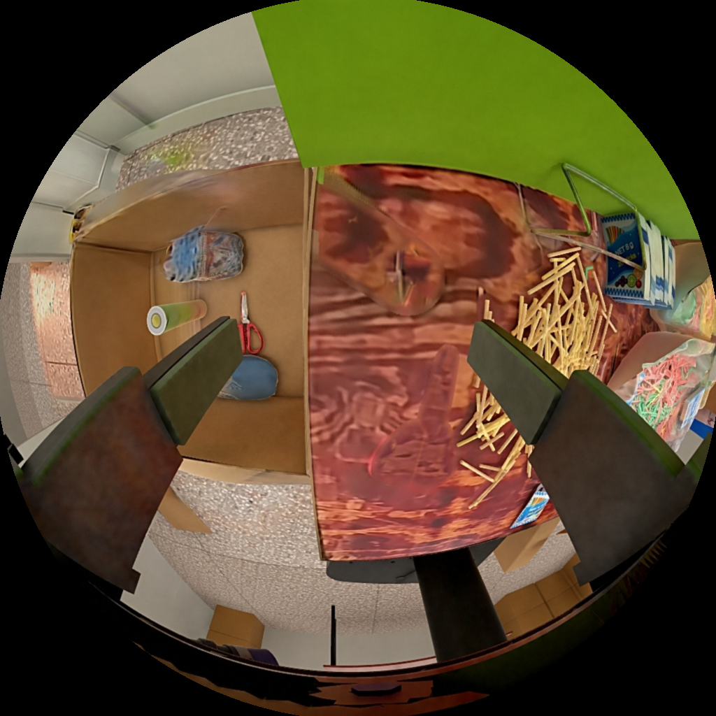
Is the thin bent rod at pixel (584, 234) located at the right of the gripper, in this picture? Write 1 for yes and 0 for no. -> 1
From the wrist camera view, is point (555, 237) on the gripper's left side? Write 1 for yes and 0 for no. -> 0
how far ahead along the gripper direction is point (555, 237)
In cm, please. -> ~13.8 centimetres.
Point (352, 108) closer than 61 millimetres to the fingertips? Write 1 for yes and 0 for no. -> 0
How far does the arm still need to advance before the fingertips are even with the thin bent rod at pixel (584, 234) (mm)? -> ~83 millimetres.
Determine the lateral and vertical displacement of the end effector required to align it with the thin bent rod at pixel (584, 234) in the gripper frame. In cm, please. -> Right 20.1 centimetres, up 6.9 centimetres.
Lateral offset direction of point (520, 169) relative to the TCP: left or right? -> Right.
